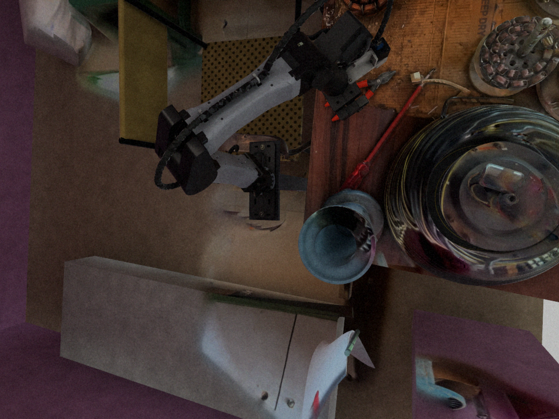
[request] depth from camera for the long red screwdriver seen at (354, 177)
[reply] 0.842m
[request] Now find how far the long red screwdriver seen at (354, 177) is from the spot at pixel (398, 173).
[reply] 0.112m
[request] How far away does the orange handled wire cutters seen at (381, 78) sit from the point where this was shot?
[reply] 0.830m
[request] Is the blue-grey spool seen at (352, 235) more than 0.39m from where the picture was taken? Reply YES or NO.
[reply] YES
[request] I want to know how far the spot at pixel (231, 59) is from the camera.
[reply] 1.458m
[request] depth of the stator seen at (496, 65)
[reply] 0.680m
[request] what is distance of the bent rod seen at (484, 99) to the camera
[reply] 0.762m
